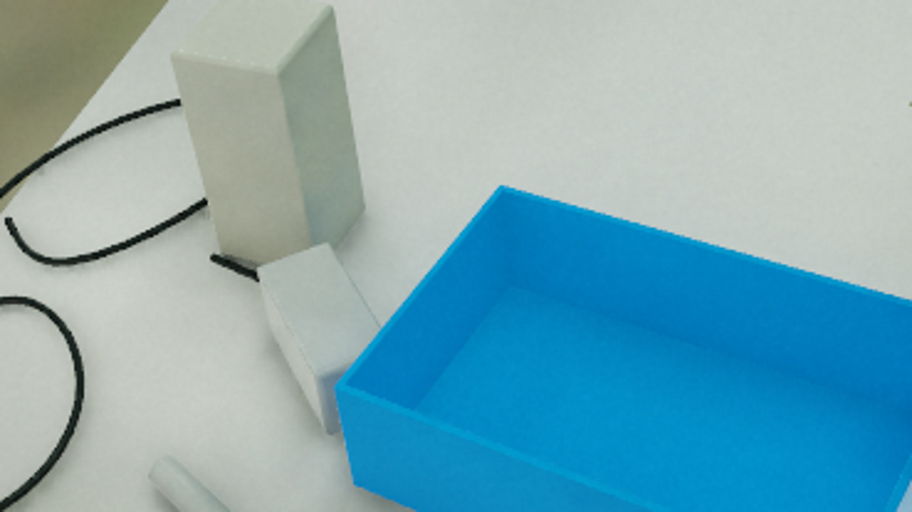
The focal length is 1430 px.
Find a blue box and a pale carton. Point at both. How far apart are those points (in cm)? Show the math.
Blue box: at (695, 387), depth: about 66.9 cm
Pale carton: at (275, 95), depth: about 68.7 cm
Offset in the image plane: about 24.1 cm
Depth offset = 68.7 - 66.9 = 1.8 cm
Total distance = sqrt(offset in the image plane^2 + depth offset^2) = sqrt(24.1^2 + 1.8^2) = 24.2 cm
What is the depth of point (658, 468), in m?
0.639
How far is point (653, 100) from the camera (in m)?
0.832
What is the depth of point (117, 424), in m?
0.719
